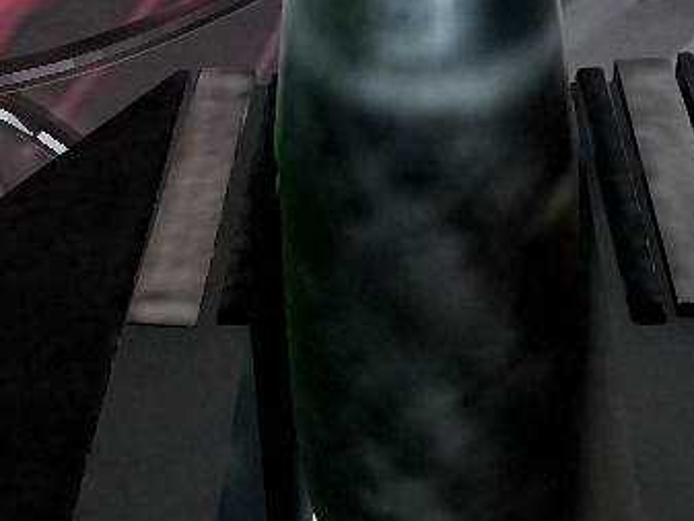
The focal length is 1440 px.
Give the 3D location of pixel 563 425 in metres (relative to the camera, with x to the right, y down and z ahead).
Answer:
(0.011, 0.008, 0.070)

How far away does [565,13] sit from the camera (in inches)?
6.27

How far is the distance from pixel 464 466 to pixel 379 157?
1.7 centimetres

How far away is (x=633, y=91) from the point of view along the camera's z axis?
0.069 metres

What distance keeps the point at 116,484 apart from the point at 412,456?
0.071 feet

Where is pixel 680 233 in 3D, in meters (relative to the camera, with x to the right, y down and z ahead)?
(0.014, -0.001, 0.059)

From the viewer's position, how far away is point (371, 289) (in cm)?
6.3

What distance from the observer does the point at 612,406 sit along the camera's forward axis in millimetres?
55

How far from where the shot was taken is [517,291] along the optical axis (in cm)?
6.3

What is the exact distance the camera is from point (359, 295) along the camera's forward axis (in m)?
0.063

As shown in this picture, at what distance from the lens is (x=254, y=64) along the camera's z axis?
170 mm

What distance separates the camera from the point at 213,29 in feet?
0.545

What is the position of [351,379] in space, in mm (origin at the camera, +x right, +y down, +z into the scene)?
(0, 5, 66)

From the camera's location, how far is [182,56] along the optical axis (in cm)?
16.8

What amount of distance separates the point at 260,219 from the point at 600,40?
0.108 m
